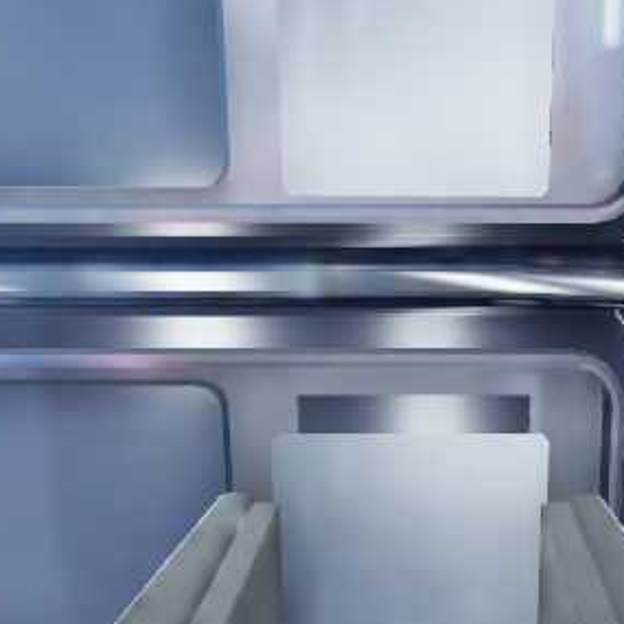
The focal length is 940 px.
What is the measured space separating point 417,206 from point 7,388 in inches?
2.28

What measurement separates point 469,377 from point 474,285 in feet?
0.040

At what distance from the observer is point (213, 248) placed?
120mm

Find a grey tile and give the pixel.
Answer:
[366, 616]

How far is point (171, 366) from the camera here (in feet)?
0.384

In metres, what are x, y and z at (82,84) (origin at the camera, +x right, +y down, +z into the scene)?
(-0.027, -0.027, 0.119)

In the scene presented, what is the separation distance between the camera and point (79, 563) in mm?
129

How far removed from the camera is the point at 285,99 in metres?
0.112

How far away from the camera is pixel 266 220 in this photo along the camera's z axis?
11.3 centimetres

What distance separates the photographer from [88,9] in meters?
0.117

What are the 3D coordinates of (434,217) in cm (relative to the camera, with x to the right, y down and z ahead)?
(1.5, -1.1, 11.0)

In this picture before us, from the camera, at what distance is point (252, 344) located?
0.121 metres

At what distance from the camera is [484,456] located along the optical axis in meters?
0.104

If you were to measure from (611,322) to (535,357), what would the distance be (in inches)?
0.49

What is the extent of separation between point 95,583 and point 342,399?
4.3 cm
